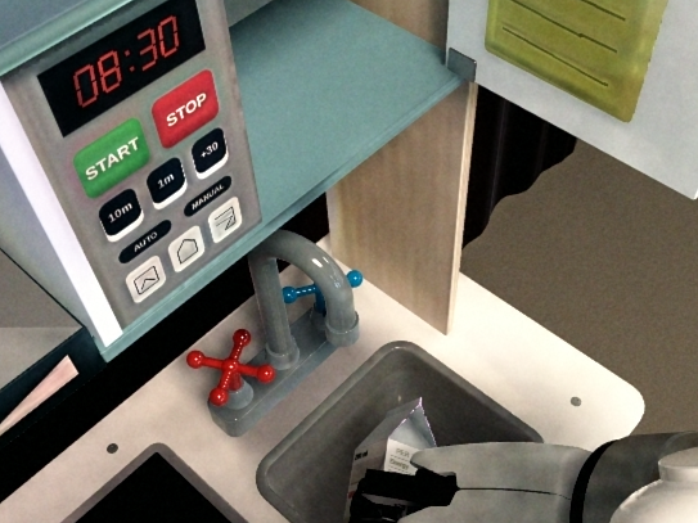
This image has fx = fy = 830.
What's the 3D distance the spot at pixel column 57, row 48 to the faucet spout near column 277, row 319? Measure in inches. approx 12.7 in
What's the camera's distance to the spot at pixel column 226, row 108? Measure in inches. Roughly 12.3 in from the viewpoint.
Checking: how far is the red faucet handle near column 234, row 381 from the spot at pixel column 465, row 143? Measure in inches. Close to 8.7 in.
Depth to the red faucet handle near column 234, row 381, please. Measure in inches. 21.9 in from the camera.
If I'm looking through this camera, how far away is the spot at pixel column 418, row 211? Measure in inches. Approximately 21.6 in.
